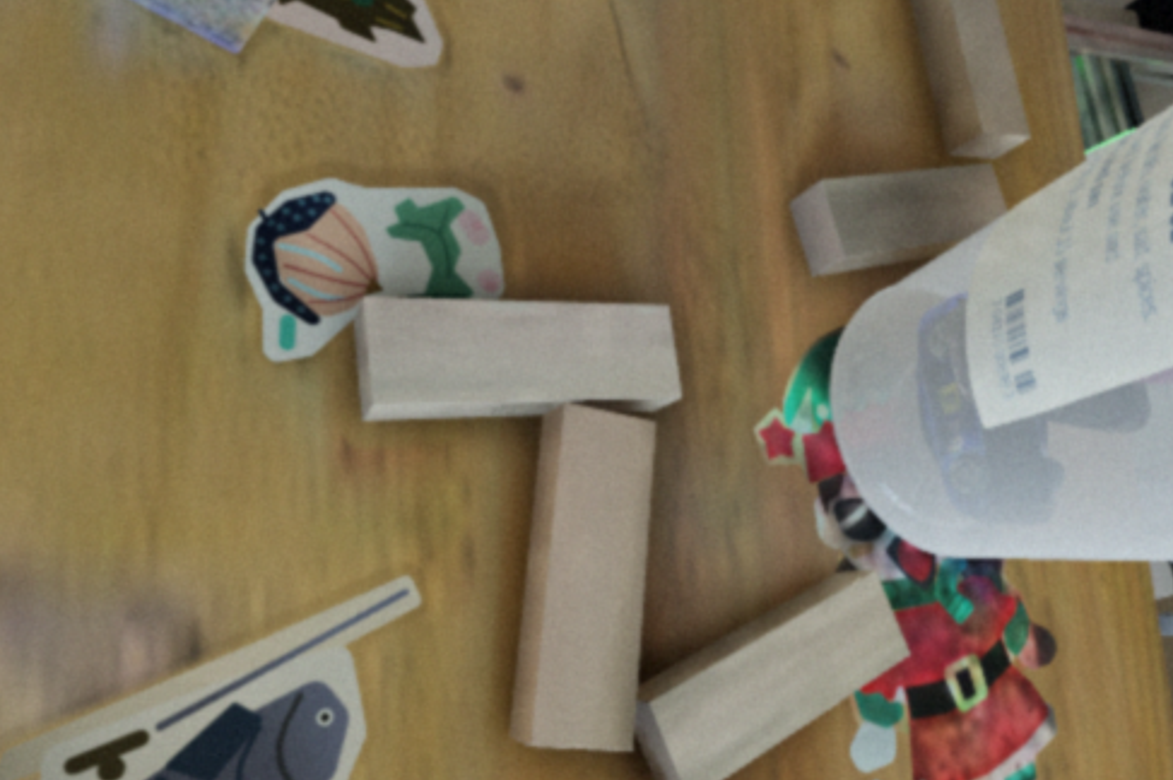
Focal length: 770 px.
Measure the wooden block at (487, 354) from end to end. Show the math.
Actual span ≈ 7.7 cm
Edge pixels: (356, 359), (673, 348)
Apparent span = √((673 - 356)² + (359 - 348)²) = 317 px
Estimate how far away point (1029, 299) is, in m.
0.16
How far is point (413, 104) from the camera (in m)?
0.19
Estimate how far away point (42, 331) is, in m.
0.15
